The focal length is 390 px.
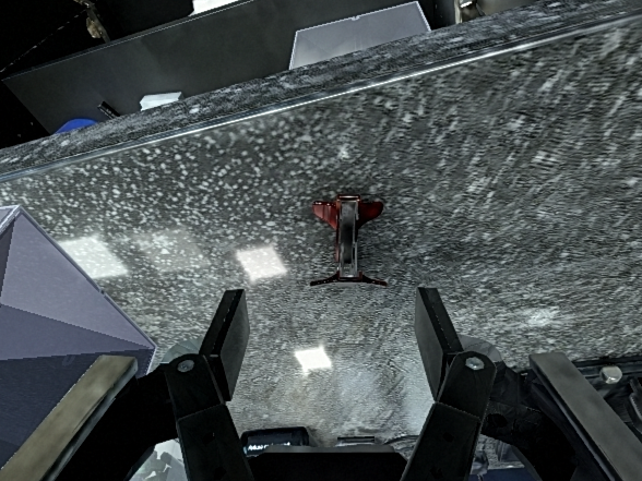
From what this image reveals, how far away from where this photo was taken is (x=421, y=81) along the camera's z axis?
156 mm

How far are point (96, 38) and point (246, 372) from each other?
742mm

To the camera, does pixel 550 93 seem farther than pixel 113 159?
No

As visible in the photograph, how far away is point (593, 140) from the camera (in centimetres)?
17.2

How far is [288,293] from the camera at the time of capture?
0.26 m

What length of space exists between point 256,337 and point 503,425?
0.22 m

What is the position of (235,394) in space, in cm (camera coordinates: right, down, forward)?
(-8.3, 15.3, 38.4)

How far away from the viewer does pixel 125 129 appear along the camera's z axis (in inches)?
7.75

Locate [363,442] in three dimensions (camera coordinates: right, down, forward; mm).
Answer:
(52, 244, 461)

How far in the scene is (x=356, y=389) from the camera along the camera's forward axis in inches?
14.62

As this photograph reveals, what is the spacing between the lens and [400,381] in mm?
356

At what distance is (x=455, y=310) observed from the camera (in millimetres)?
271

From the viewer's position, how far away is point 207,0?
2.477ft

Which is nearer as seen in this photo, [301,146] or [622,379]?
[301,146]

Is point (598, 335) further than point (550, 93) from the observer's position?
Yes

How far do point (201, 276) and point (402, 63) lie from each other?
6.71 inches

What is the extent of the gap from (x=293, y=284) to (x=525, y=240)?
14.2 centimetres
